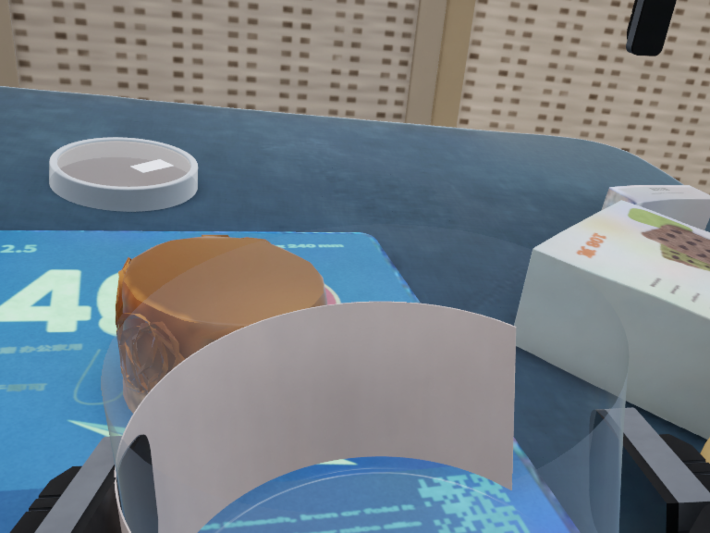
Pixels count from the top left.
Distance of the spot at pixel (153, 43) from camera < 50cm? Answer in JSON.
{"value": false}
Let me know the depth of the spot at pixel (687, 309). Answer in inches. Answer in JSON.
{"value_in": 12.5}
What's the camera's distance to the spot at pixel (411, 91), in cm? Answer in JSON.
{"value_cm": 102.6}
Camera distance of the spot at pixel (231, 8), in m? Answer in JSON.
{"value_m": 0.931}
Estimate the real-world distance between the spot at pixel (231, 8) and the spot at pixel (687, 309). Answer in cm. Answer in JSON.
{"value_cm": 73.3}
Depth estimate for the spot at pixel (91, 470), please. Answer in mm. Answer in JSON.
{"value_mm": 129}
